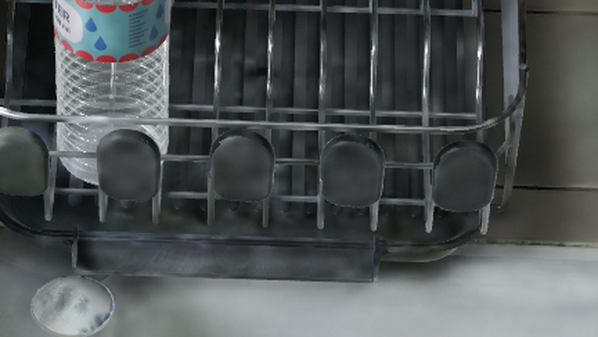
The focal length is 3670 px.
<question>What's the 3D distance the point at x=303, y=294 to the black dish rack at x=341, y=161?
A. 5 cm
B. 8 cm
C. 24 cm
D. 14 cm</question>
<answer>D. 14 cm</answer>
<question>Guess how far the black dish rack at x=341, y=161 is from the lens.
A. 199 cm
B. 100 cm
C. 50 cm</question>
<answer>A. 199 cm</answer>
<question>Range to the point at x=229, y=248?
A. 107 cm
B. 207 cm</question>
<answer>B. 207 cm</answer>
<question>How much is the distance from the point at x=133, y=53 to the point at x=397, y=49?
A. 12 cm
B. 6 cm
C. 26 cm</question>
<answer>C. 26 cm</answer>
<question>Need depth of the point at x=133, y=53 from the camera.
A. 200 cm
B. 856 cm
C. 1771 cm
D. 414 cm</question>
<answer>A. 200 cm</answer>
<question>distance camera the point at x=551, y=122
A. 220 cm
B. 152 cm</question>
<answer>A. 220 cm</answer>
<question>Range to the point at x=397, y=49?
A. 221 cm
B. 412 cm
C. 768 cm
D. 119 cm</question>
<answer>A. 221 cm</answer>
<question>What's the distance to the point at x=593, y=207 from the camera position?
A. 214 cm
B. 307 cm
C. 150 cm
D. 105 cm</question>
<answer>A. 214 cm</answer>
